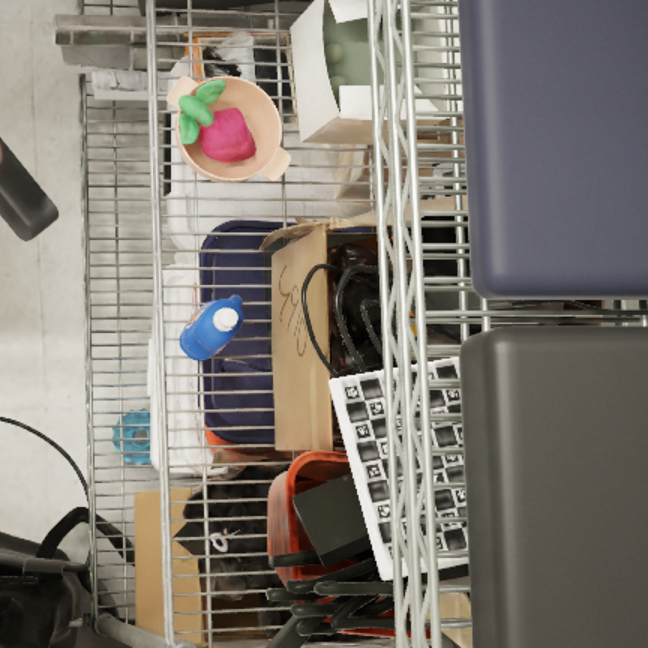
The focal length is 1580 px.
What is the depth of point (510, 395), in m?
0.869
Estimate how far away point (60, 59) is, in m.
2.526
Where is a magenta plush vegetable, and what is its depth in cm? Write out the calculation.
Location: (228, 132)
Endpoints: (195, 95), (229, 163)
Span in pixels = √((229 - 195)² + (163 - 95)²) = 76 px
True span ≈ 8.8 cm
Distance = focal length × true span / span in pixels = 1580 × 8.8 / 76 = 182.9 cm
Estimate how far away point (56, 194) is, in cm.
249.7
